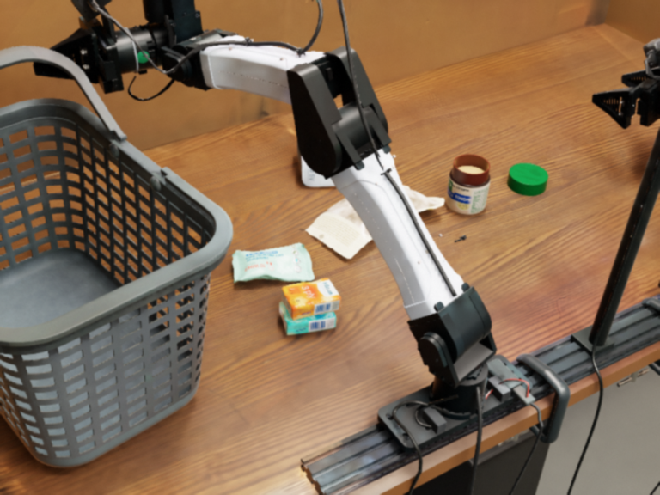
i need the depth for the orange tissue pack seen at (307, 295)
Give it in m. Return JSON.
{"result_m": 1.3}

i need the depth for the surface at (461, 34)
Give it in m. Return JSON.
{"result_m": 1.9}

i need the depth for the grey plastic basket seen at (59, 345)
Give it in m. Return JSON.
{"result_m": 0.9}

i need the depth for the black cable seen at (572, 482)
Give it in m. Return JSON.
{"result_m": 1.3}

i need the depth for the surface at (316, 32)
Give it in m. Return JSON.
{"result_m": 1.0}

i need the depth for the surface at (185, 140)
Give it in m. Return JSON.
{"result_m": 1.7}

Depth check: which is nearer the camera, the surface at (125, 119) or the surface at (340, 118)? Return JSON.
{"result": "surface at (340, 118)"}

Is the surface at (512, 211) out past 0.9 m from the camera? Return JSON.
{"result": true}

